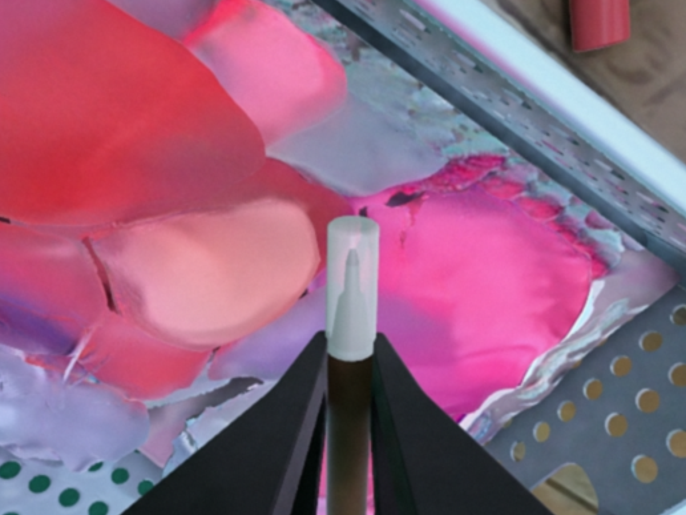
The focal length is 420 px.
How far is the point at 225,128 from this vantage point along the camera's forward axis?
106 millimetres

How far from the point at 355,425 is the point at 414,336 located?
0.056m

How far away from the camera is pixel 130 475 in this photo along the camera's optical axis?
0.725 feet

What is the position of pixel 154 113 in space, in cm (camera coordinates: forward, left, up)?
(10.2, 4.6, 3.5)

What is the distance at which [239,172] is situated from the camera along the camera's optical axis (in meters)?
0.114

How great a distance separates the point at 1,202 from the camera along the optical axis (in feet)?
0.396

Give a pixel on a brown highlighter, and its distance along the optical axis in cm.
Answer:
(346, 281), 9.5 cm

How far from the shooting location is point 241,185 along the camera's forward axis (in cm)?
12.9

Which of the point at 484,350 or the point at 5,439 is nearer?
the point at 484,350

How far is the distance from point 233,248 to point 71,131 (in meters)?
0.051

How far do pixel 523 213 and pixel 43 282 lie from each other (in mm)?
161

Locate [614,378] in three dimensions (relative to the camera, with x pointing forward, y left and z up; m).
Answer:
(0.162, -0.103, -0.045)

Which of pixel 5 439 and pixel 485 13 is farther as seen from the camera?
pixel 5 439

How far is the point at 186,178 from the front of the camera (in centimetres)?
11.6

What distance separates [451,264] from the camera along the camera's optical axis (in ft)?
0.469

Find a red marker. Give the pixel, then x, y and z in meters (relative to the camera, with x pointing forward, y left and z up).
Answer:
(608, 17), at (0.150, -0.099, 0.090)

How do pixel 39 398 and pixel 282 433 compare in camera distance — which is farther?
pixel 39 398

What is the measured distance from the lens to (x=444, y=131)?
13.8cm

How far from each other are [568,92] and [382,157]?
6.3 cm
